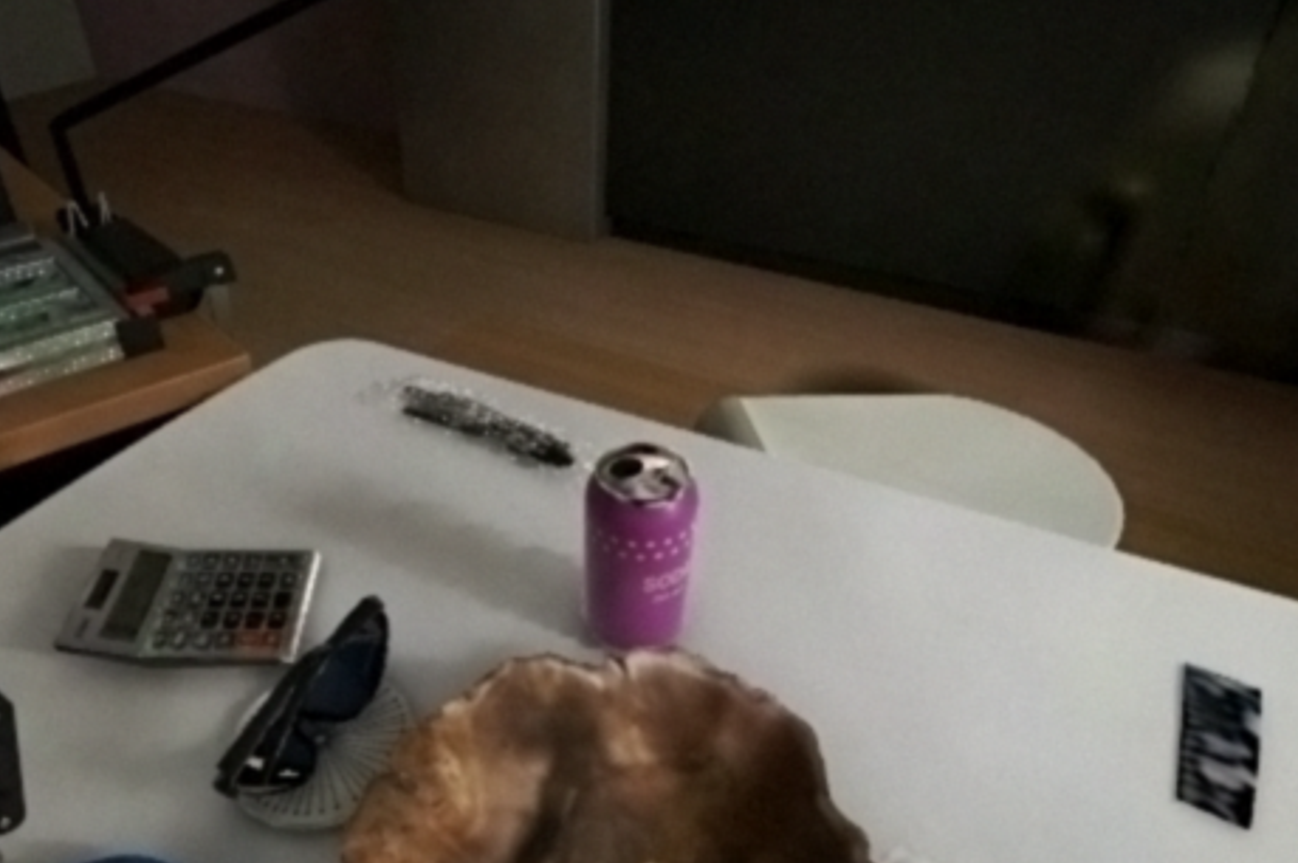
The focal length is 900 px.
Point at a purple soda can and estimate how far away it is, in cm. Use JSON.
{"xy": [636, 542], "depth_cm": 49.8}
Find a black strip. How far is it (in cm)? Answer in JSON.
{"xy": [1206, 776], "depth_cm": 48.3}
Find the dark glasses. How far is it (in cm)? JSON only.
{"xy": [314, 695], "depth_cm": 52.3}
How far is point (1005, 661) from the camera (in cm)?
55.2
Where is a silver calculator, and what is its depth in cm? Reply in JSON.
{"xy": [272, 593], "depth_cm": 59.1}
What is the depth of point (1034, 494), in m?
0.960
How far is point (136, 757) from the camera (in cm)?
50.8
